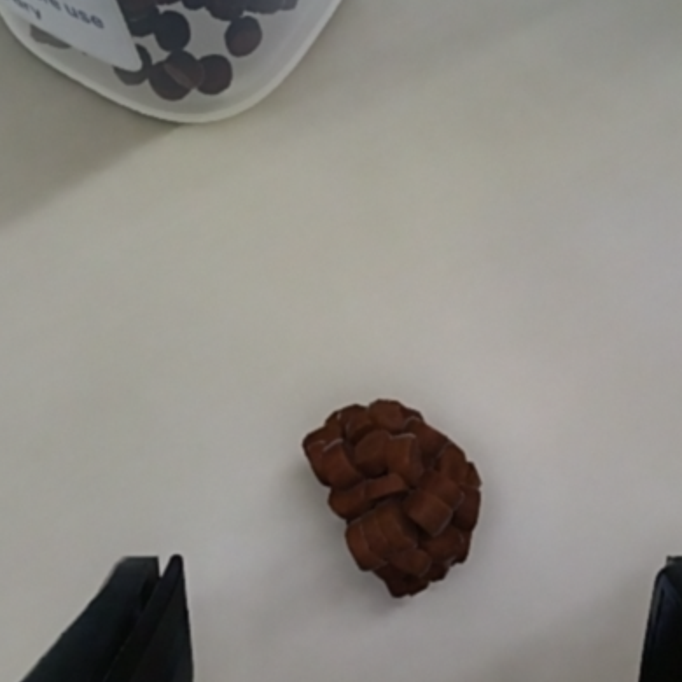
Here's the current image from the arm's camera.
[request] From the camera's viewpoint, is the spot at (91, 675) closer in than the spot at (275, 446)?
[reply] Yes
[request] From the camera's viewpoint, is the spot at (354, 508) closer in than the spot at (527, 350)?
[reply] Yes
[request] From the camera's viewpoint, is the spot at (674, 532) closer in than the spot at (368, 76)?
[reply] Yes
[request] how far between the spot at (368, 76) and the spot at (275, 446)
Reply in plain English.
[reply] I'd say 2.8 inches.
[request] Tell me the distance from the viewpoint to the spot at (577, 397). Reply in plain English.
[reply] Its depth is about 6.4 inches.
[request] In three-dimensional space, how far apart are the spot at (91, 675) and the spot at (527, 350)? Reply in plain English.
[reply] 3.9 inches or so.
